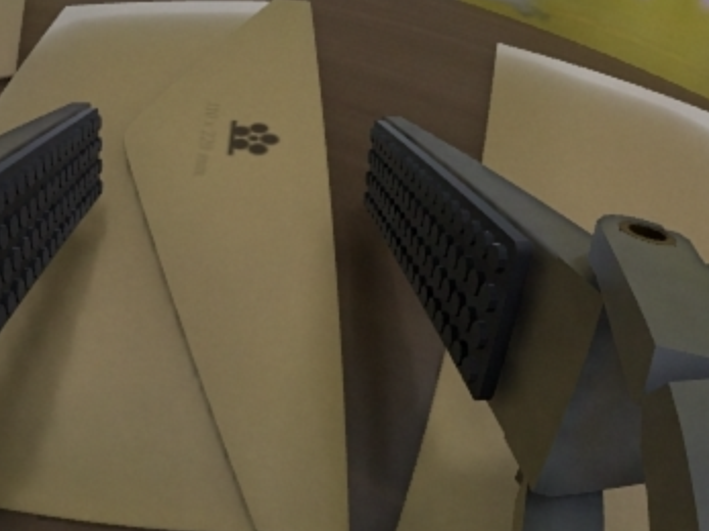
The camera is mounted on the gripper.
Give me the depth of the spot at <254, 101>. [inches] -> about 6.7 inches
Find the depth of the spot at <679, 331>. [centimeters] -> about 3.2 centimeters
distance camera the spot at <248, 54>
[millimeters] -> about 191 millimeters
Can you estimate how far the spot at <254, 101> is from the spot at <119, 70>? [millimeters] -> about 52 millimeters
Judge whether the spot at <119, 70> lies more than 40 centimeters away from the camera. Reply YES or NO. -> NO
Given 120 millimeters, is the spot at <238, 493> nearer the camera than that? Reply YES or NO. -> YES
